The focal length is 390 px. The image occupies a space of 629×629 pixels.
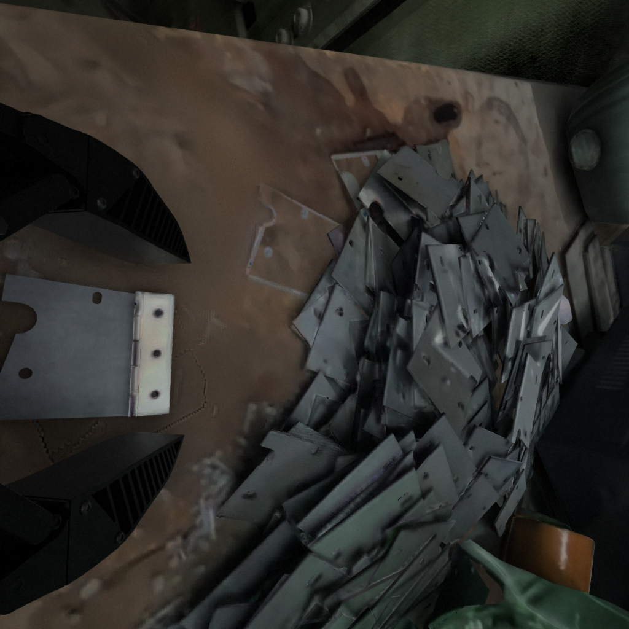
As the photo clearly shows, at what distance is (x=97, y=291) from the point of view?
6.96 inches

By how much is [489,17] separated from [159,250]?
506 mm

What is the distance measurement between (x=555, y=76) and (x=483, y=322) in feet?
1.97

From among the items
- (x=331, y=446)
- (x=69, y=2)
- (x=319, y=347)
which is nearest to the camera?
(x=331, y=446)

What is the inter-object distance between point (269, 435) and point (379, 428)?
0.242ft

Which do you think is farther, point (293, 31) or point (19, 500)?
point (293, 31)

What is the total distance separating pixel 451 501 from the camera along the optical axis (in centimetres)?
26.2

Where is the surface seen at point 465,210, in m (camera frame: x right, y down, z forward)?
(0.119, -0.082, 0.311)

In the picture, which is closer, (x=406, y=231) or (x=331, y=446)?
(x=331, y=446)

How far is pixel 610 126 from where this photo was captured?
1.599 feet

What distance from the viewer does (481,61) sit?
1.808 feet

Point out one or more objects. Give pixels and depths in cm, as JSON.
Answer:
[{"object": "grey slab", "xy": [585, 324], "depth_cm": 58.4}, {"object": "white hinge", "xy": [157, 376], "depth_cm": 18.8}, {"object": "grey metal plate", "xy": [78, 356], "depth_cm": 17.1}, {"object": "loose grey plate", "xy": [509, 385], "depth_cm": 30.3}]

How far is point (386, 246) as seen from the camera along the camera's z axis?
28.3cm

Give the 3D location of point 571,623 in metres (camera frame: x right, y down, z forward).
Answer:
(0.160, 0.192, 0.245)

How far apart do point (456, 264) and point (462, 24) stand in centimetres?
35.4

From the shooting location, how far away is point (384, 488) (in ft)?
0.68

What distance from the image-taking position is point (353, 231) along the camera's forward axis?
276mm

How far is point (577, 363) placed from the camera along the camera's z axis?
0.54 m
